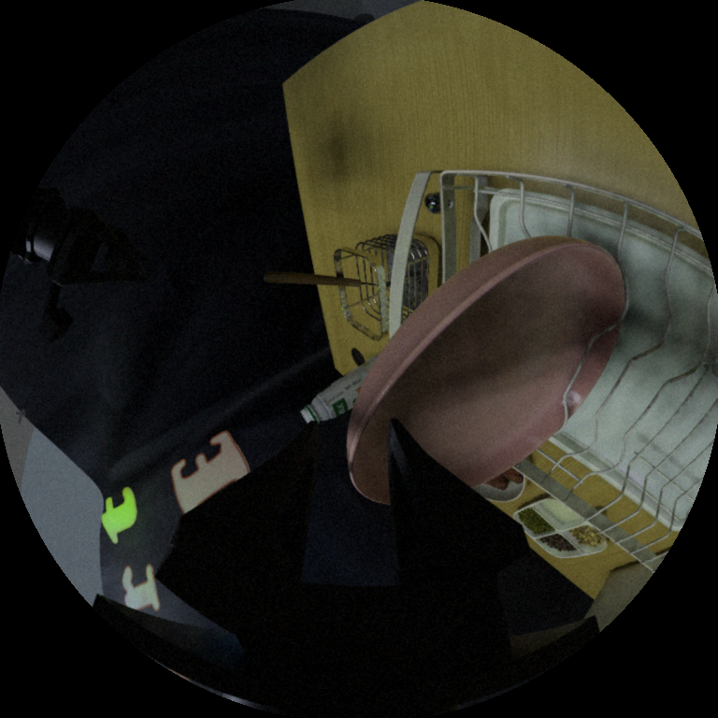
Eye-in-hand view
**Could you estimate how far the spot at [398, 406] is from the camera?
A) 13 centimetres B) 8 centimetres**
A

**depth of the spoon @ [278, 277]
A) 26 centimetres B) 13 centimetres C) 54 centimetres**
A

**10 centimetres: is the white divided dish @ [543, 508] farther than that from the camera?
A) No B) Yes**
B

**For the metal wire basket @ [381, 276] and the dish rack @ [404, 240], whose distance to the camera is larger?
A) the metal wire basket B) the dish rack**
A

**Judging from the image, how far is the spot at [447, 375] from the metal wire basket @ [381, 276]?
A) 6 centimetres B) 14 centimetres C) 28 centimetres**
B

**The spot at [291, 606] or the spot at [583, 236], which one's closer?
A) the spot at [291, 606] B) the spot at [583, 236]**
A

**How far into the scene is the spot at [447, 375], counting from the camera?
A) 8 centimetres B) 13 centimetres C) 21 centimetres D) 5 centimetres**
B

